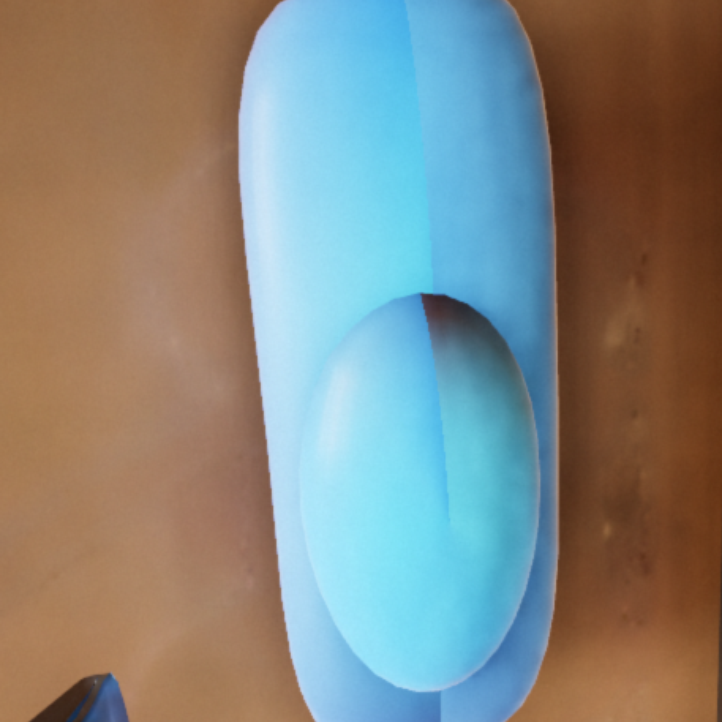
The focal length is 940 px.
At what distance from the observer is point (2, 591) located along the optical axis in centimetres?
16.7

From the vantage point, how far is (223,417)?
16.8 centimetres

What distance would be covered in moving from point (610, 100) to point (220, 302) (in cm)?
7.8

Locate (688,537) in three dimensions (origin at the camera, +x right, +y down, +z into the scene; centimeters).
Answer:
(7.0, 3.8, 19.7)

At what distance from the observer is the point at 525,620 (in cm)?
15.9

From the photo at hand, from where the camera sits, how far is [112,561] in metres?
0.170

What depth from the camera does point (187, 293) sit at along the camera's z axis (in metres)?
0.161

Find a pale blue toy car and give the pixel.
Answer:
[368, 158]

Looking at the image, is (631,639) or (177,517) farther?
(631,639)

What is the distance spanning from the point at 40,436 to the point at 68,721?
3.33 inches

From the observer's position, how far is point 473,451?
0.136 meters

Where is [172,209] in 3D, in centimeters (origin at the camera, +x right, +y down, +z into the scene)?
(-3.1, -2.5, 15.8)

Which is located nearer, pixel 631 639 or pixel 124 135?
pixel 124 135

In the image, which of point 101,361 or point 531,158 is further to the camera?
point 101,361

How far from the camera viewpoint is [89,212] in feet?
0.508

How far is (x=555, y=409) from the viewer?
0.500 feet
